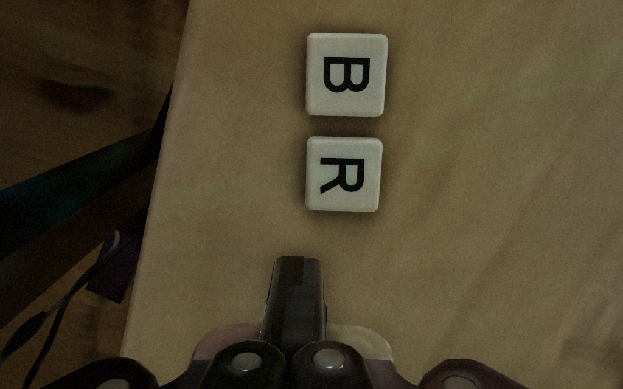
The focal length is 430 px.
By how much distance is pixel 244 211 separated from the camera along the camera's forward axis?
0.117 m

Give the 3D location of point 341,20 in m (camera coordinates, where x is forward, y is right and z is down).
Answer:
(0.102, 0.007, -0.042)

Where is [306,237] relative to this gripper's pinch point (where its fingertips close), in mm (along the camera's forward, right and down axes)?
(7, 2, -13)

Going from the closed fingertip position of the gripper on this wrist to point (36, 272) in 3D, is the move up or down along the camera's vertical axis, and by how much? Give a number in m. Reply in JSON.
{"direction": "down", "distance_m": 0.044}

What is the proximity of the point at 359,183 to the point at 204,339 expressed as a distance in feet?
0.173

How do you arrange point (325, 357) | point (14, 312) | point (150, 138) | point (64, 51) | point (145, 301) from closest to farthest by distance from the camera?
1. point (325, 357)
2. point (145, 301)
3. point (14, 312)
4. point (150, 138)
5. point (64, 51)

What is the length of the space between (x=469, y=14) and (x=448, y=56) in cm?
1.0

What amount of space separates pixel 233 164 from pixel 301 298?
0.043m

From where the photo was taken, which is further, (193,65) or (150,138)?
(150,138)

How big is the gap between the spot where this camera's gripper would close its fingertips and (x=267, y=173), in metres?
0.031

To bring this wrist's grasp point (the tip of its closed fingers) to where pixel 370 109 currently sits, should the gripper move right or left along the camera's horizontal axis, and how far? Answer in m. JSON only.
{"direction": "right", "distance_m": 0.018}

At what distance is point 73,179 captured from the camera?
0.435m

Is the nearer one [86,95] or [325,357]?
[325,357]

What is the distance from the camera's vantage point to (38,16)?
0.822 meters

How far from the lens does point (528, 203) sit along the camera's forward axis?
11.6 cm

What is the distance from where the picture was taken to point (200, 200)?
0.116 metres

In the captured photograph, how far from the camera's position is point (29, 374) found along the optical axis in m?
0.482

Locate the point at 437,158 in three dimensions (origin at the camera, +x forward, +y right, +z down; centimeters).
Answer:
(11.2, 3.3, -0.9)

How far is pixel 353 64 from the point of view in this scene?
10.0 centimetres

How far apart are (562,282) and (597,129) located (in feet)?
0.143

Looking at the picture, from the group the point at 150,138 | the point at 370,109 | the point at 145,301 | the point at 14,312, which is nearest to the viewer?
the point at 370,109

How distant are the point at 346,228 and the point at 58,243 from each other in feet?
1.194

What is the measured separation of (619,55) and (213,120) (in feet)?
0.332

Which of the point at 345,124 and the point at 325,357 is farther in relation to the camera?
the point at 345,124

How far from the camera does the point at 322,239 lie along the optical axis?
0.119 meters

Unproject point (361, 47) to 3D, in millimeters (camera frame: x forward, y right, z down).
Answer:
(99, 11, -34)

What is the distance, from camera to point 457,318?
126 mm
